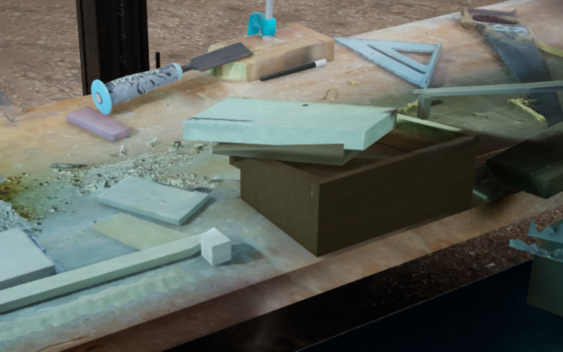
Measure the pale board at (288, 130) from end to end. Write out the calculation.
True size ~ 23.4 cm
Edge pixels: (184, 123), (381, 137)
Size in pixels = sqrt((381 - 184)**2 + (137 - 123)**2) = 197 px
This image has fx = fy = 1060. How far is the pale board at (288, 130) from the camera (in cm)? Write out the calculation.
Distance from the camera = focal length * true size / size in pixels = 1060 * 23.4 / 197 = 125.9 cm
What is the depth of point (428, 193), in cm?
123.0
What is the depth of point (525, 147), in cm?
132.8
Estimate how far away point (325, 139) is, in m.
1.188
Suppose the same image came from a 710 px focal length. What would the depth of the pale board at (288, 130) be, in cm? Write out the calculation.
Distance from the camera = focal length * true size / size in pixels = 710 * 23.4 / 197 = 84.3 cm
